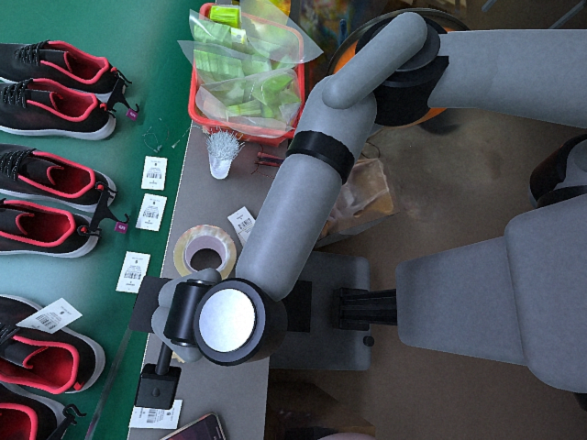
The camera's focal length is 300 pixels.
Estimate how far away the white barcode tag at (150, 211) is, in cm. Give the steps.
True size: about 7.8 cm
Edges: (146, 229), (155, 195)
Apparent size = sqrt((155 - 146)^2 + (229 - 195)^2) = 35 px
Depth = focal length * true size / apparent size = 300 * 7.8 / 35 = 66.9 cm
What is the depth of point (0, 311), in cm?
49.3
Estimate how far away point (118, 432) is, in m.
0.532
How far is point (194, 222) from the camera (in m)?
0.654
